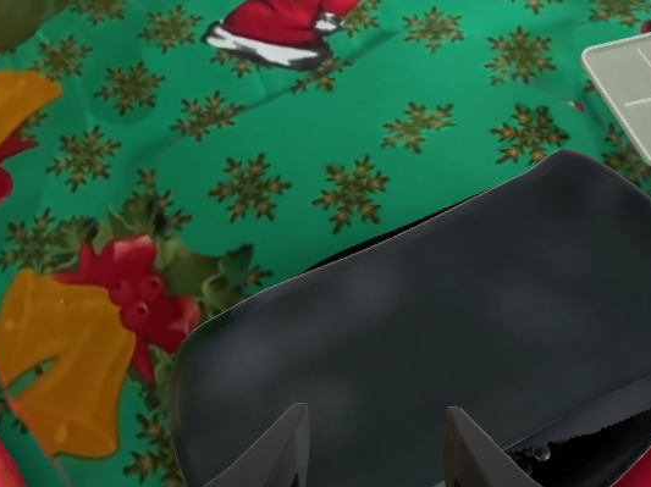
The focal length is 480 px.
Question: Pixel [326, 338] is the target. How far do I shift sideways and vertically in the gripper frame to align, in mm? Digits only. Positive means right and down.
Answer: (-19, 19)

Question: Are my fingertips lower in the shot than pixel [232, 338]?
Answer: Yes

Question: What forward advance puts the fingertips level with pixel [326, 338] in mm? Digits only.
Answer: 67

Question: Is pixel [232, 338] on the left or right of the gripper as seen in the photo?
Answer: left

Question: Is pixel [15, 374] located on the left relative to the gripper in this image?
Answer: Yes

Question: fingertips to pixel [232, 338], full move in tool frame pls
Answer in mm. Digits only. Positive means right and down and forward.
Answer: (-55, 21, 69)

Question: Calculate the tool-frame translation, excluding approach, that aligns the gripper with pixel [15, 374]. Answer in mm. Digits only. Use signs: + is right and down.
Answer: (-179, 66)

